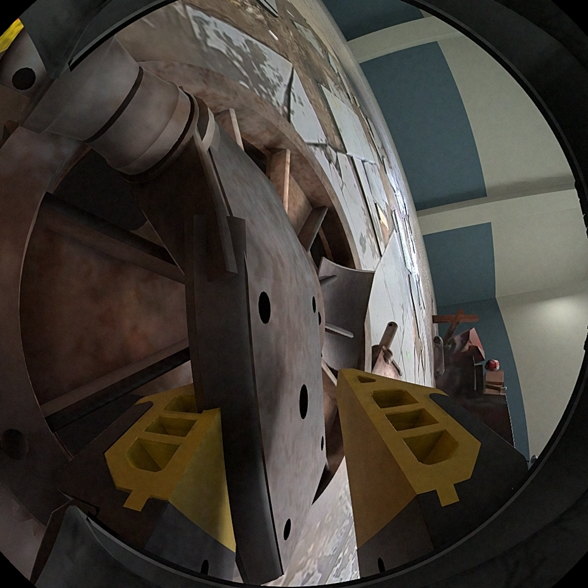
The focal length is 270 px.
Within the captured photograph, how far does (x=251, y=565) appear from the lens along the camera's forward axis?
2.39 inches

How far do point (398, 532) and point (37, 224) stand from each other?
0.432 ft

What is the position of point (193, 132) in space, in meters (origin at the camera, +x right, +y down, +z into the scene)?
(-0.031, -0.050, 0.070)

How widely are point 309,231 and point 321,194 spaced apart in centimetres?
4.9

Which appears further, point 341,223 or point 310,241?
point 341,223

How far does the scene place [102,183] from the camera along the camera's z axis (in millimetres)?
104

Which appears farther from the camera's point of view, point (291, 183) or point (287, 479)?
point (291, 183)

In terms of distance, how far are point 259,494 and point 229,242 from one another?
75 millimetres

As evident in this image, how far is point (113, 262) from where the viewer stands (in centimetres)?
8.8

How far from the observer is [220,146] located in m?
0.09

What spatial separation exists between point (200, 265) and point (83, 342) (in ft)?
0.18

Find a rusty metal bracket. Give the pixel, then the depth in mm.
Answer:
[258, 290], 78 mm

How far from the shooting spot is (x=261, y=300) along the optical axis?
3.43 inches

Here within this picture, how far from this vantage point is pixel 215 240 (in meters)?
0.07

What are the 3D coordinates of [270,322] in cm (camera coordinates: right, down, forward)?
(-0.7, 0.9, 8.6)

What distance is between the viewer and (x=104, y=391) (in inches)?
2.59

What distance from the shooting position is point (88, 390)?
0.213 ft

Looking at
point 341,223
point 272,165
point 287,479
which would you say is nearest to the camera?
point 287,479
